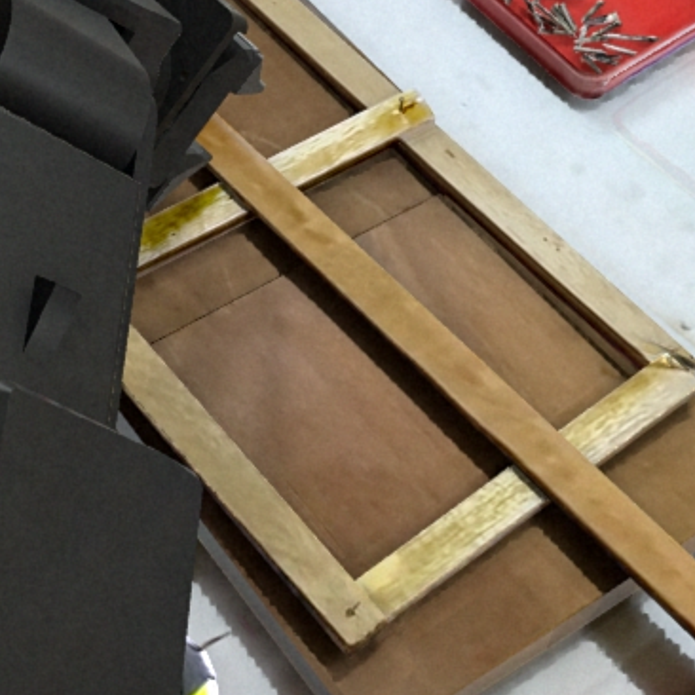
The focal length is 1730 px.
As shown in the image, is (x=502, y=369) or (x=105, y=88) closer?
(x=105, y=88)

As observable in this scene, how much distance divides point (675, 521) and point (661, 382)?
6.2 centimetres

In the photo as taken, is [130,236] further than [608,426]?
No

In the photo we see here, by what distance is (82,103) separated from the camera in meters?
0.55

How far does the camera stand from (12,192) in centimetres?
51.5

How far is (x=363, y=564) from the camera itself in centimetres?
71.7

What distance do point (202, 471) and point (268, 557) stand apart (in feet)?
0.16

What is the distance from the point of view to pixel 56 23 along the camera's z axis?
0.55 m

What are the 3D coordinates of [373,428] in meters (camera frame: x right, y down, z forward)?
(0.011, 0.035, 0.756)

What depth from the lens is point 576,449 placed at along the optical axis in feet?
2.40

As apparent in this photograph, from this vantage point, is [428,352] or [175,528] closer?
[175,528]

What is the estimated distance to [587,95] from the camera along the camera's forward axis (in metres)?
0.90

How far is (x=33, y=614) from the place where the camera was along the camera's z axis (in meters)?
0.44

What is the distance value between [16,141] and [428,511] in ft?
0.93

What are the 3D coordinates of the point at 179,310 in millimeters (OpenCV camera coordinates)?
(-77, -17, 790)

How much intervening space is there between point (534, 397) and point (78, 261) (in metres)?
0.30

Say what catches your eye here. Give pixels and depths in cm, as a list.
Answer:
- long wood strip (557, 462): 72.8 cm

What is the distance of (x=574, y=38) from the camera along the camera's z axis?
0.93 meters
